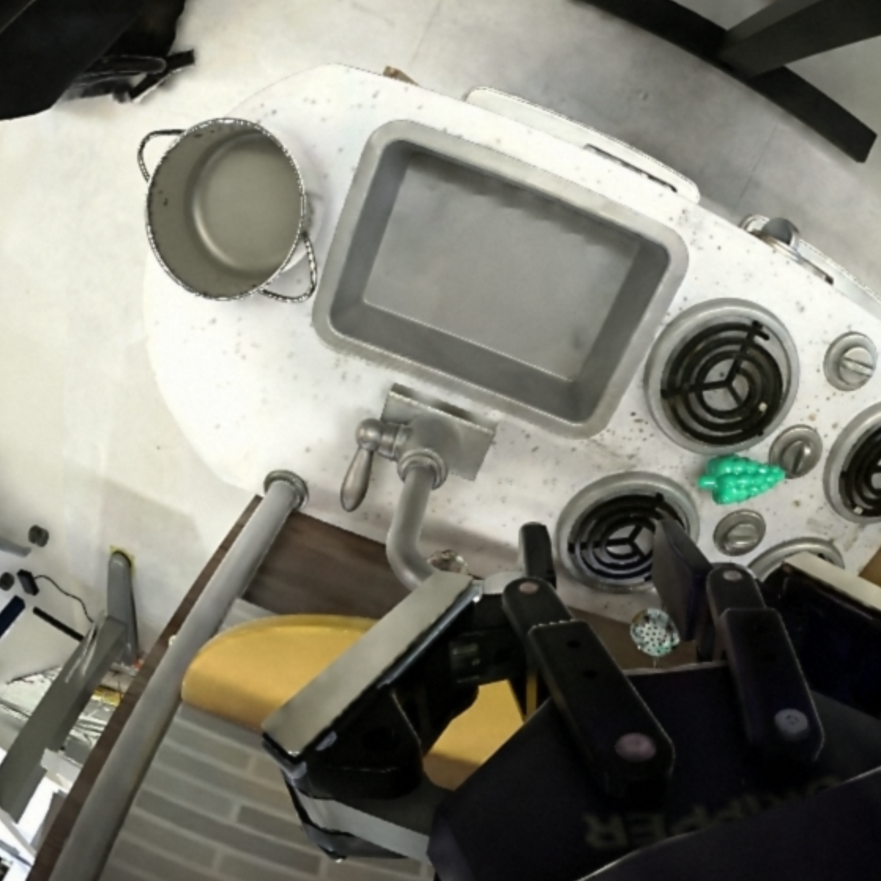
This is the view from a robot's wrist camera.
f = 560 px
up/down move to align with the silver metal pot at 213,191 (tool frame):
up 6.7 in
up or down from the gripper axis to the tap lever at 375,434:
down
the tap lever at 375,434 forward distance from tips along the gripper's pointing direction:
9.5 in
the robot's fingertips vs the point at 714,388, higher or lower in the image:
lower
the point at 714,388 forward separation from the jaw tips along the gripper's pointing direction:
10.2 in
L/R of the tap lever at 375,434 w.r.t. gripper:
left
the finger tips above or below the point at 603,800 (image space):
above
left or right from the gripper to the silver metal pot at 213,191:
left
